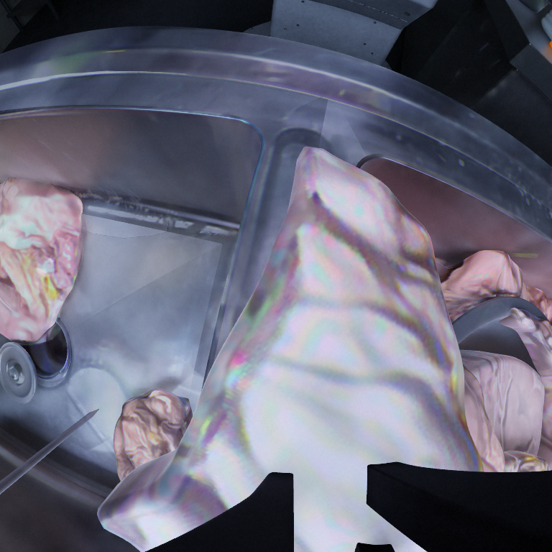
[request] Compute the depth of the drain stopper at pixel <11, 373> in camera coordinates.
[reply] 9.5 inches
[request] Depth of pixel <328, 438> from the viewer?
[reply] 2.0 inches
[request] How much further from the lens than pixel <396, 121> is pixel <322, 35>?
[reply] 6.8 inches
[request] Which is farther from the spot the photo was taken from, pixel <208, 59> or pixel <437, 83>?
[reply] Pixel <437, 83>
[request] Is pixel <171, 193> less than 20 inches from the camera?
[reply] Yes
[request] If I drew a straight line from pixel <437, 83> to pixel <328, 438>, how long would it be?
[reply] 35.2 inches
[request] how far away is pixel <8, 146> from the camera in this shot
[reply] 6.4 inches
